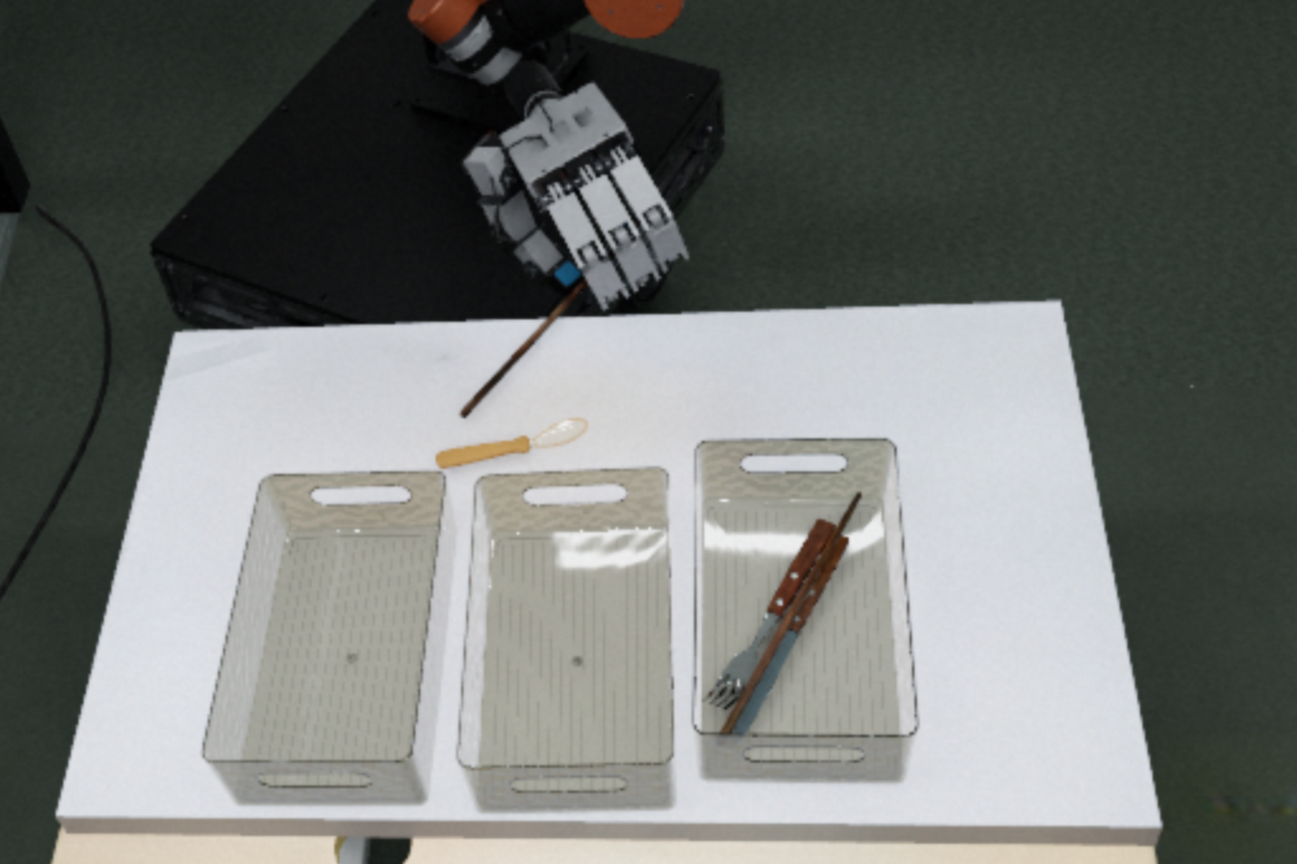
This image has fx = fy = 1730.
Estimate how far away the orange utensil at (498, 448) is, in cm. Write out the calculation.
Physical size: about 13.0 cm
Edge pixels: (438, 464), (587, 426)
Size in the image = sqrt((587 - 438)^2 + (464 - 426)^2) = 154 px
Depth = focal length * physical size / size in the image = 1730 * 13.0 / 154 = 146.0 cm
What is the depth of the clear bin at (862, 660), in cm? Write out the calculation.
Physical size: about 15.9 cm
Edge pixels: (694, 611), (909, 611)
Size in the image = 909 - 694 = 215 px
Depth = focal length * physical size / size in the image = 1730 * 15.9 / 215 = 127.9 cm
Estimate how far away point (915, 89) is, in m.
2.709
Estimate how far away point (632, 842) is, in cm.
126.8
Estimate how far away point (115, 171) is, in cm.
283.8
